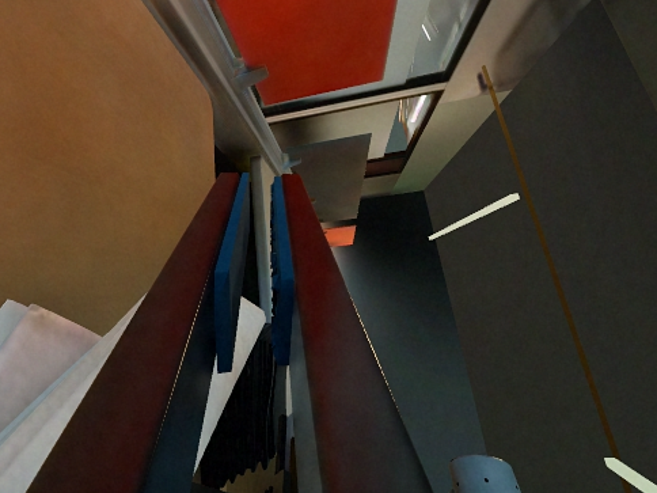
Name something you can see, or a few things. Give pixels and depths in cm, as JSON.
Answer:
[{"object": "folded black towel", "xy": [262, 345], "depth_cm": 43.1}]

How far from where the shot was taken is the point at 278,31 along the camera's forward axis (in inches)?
19.61

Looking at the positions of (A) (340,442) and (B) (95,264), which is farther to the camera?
(B) (95,264)

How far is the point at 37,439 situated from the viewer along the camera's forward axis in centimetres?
11.2

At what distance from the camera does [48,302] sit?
19.9cm

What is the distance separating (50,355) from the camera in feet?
0.441

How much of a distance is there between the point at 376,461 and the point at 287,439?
308 mm

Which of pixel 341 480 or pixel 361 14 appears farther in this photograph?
pixel 361 14

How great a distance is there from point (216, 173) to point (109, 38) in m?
0.492

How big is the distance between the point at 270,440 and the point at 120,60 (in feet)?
1.648

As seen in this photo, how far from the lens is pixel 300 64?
0.598 meters

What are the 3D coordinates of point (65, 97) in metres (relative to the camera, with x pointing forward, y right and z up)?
(0.208, -0.236, 0.134)

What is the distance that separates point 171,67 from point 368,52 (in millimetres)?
413

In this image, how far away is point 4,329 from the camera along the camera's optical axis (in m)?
0.119

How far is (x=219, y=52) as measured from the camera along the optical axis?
0.487 meters

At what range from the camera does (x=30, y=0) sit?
17.2cm

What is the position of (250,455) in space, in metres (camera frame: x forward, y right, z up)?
(0.406, -0.110, -0.243)

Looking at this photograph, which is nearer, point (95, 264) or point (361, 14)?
point (95, 264)
